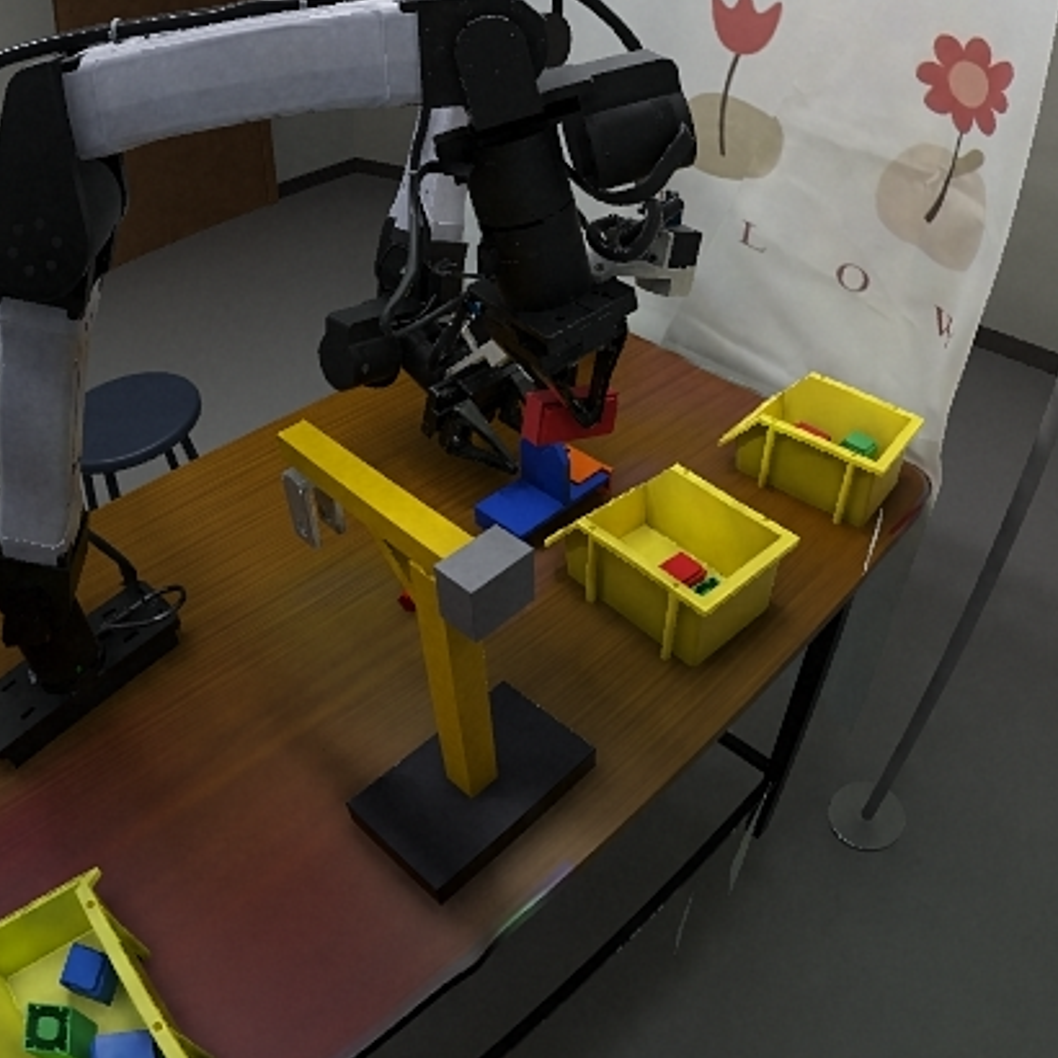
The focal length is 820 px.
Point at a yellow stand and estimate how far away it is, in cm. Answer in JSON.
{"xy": [468, 767], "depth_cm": 48.0}
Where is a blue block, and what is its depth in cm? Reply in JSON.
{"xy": [81, 974], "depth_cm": 35.9}
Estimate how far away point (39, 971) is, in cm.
36.9
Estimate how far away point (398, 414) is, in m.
0.904
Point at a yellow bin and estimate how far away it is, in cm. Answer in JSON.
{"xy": [816, 403], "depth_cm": 86.1}
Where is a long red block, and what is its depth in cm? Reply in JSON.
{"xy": [545, 416], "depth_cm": 52.6}
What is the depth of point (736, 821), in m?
1.089
